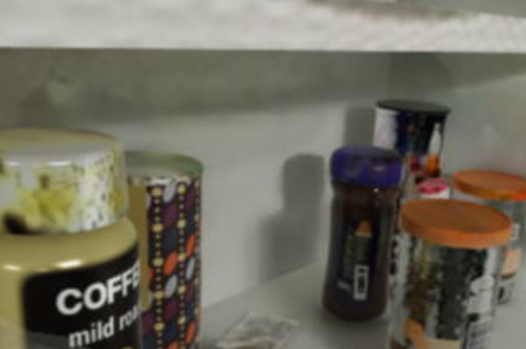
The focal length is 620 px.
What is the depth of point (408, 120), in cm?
56.2
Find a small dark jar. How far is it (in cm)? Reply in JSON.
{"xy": [345, 278], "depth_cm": 52.3}
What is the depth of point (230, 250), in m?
0.548
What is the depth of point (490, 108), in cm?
61.2
